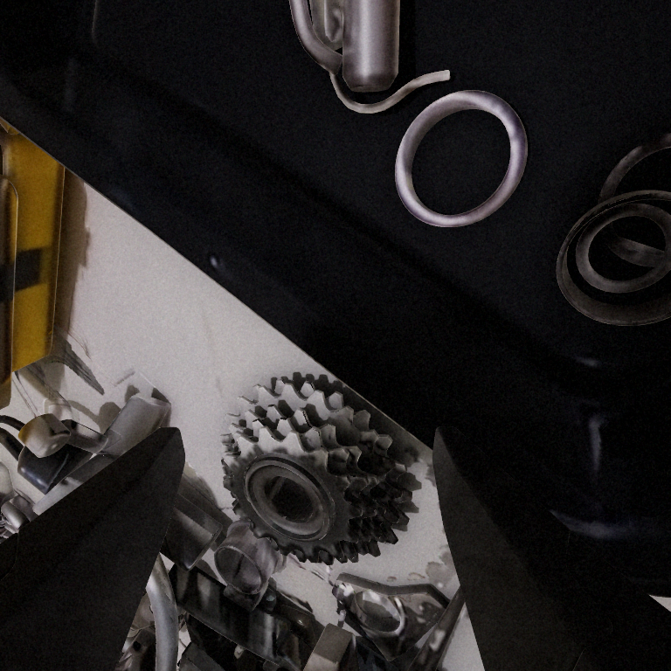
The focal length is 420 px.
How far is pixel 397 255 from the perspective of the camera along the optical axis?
5.74 inches

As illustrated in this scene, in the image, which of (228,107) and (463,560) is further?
(228,107)

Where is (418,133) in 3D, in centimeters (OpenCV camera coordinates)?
(2.4, -5.9, 12.4)

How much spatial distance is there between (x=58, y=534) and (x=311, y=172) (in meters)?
0.124

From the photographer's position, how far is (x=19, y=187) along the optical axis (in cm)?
19.0

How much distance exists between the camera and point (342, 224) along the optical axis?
151mm

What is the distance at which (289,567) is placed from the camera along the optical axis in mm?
237

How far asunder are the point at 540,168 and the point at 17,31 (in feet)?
0.642

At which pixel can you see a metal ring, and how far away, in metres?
[403, 178], 0.129 metres

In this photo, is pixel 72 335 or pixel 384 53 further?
pixel 72 335

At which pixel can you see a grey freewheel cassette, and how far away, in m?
(318, 474), 0.161 m

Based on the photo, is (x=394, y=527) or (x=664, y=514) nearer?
(x=664, y=514)

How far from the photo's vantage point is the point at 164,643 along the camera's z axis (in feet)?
0.731

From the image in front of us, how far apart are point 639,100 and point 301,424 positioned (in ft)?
0.469

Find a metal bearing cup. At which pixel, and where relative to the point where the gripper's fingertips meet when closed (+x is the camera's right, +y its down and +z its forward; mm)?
(577,300), offset (71, -35, 13)

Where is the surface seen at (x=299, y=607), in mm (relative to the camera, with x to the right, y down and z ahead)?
(-21, 157, 246)

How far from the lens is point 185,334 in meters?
0.210

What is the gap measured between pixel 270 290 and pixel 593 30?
0.109m

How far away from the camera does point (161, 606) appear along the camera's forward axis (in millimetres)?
219

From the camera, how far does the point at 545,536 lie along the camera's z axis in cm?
6.3
